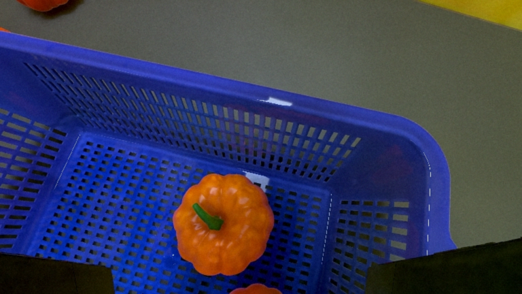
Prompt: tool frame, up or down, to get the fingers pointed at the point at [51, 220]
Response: down

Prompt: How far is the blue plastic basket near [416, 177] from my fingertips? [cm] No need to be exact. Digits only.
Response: 12

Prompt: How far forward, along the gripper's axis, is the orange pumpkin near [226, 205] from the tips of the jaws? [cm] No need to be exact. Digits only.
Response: 10

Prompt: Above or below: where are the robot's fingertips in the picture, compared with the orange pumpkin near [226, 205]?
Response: below

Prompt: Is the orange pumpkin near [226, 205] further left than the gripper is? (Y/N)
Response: Y

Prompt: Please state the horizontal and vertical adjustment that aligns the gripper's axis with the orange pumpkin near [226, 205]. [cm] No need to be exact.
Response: left by 2 and down by 3

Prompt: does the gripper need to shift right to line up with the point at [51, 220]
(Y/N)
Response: N

